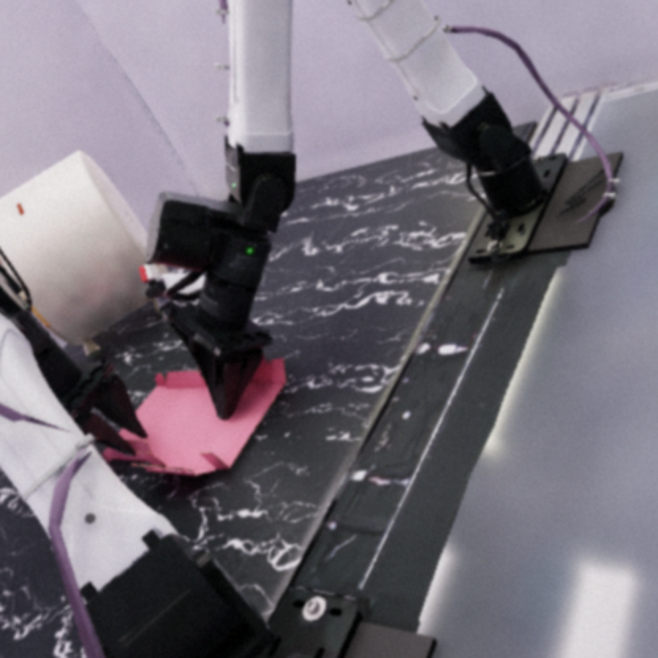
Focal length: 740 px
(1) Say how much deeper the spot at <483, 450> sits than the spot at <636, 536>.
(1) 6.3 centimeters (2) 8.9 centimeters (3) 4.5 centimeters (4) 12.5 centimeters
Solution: (4) 12.5 centimeters
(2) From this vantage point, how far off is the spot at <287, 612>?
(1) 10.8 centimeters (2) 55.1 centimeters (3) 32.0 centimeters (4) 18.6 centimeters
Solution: (2) 55.1 centimeters
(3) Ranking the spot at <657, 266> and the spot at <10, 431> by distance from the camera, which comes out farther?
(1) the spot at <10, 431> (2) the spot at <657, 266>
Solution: (2) the spot at <657, 266>
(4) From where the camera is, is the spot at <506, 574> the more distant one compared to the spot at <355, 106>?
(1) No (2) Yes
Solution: (1) No
